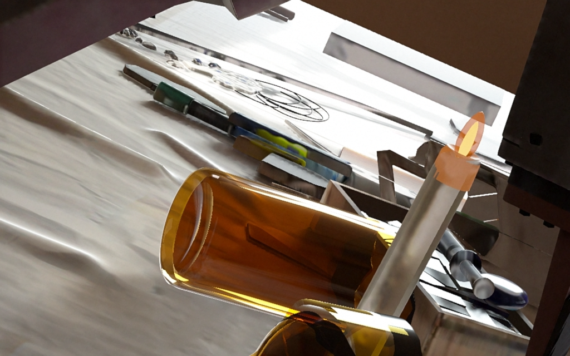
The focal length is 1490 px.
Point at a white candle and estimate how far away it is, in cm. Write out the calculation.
Location: (434, 192)
Endpoints: (410, 205), (448, 225)
Span in pixels = √((448 − 410)² + (225 − 205)²) = 43 px
Actual span ≈ 2.3 cm
Distance = focal length × actual span / span in pixels = 1490 × 2.3 / 43 = 79.7 cm
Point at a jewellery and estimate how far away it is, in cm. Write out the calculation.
Location: (245, 83)
Endpoints: (165, 50), (327, 119)
Span in pixels = √((327 − 165)² + (119 − 50)²) = 176 px
Actual span ≈ 18.1 cm
Distance = focal length × actual span / span in pixels = 1490 × 18.1 / 176 = 153.2 cm
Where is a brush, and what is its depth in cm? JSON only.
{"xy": [285, 169], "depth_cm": 122.1}
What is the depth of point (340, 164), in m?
1.273
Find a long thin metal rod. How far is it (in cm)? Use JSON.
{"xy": [171, 37], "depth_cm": 151.8}
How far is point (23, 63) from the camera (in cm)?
28.0
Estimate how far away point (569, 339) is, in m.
0.476
